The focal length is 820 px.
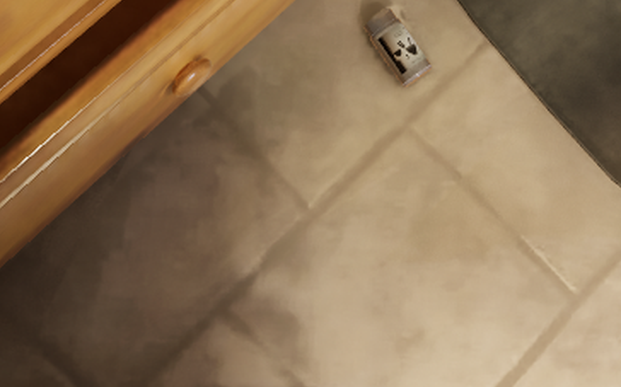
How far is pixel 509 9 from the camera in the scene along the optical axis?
1020 millimetres

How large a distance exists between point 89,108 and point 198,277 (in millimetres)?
371

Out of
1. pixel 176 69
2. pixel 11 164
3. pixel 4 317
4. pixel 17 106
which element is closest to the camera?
pixel 11 164

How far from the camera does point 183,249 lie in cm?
95.2

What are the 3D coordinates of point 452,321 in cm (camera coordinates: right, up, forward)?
(17.2, -15.4, 97.4)

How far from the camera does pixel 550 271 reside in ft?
3.26

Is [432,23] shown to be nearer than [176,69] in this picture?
No

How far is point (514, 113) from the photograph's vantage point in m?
1.01

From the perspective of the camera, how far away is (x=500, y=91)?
39.90 inches

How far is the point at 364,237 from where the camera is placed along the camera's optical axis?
975 mm

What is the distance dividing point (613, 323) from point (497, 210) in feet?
0.67

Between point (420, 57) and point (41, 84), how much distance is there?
0.42 meters

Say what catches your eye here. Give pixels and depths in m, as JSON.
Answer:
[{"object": "spice jar", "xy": [408, 58], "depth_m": 0.961}]

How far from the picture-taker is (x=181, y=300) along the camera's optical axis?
3.101 ft

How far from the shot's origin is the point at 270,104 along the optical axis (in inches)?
38.63

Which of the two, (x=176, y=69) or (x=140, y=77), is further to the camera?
(x=176, y=69)

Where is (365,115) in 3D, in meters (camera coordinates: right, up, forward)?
(0.068, 0.095, 0.992)

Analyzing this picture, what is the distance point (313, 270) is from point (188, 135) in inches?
8.39
